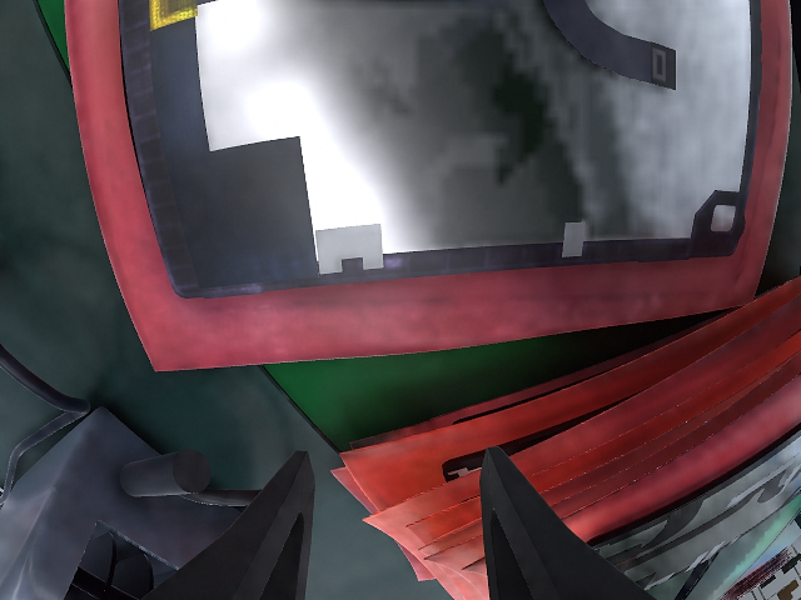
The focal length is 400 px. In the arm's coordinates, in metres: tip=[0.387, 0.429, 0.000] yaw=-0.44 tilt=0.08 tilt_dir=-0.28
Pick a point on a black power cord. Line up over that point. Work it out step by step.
Black power cord: at (9, 365)
Going straight down, the gripper lands at: (385, 339)
Gap right in the image ≈ -0.133 m
Gap up in the image ≈ 0.018 m, ignoring height (the point only appears below the landing spot because of the viewpoint)
Image right, in the arm's axes = (cos(yaw), sin(yaw)) = (cos(-0.44), sin(-0.44)) = (0.905, -0.426)
Image up, in the arm's axes = (-sin(yaw), cos(yaw)) = (0.426, 0.905)
Move = gap right × image right + gap up × image up = -0.133 × (0.905, -0.426) + 0.018 × (0.426, 0.905) = (-0.113, 0.073) m
New position = tip + move = (0.387, 0.429) + (-0.113, 0.073) = (0.274, 0.502) m
Length of the move = √((-0.113)² + 0.073²) = 0.135 m
Already lined up (within 0.02 m)? 0.135 ≥ 0.02, so no
